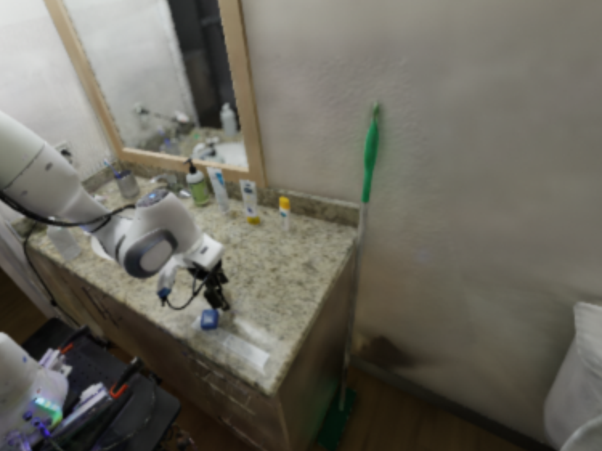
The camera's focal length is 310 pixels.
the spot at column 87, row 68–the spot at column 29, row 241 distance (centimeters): 74
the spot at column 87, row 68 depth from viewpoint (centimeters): 107
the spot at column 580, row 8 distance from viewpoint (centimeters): 59
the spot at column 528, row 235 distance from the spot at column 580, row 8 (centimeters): 44
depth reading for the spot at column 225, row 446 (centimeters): 128
